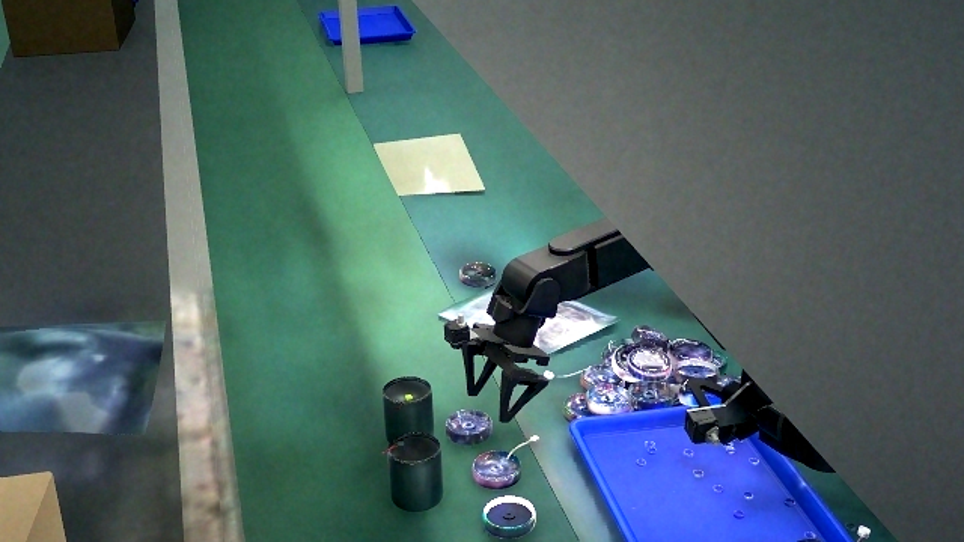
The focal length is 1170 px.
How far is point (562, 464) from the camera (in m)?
1.537
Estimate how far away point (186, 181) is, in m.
2.461
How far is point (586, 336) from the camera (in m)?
1.851
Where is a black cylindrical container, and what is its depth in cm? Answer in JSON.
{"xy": [411, 482], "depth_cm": 143.7}
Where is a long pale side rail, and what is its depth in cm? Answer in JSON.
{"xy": [210, 437], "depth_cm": 161.1}
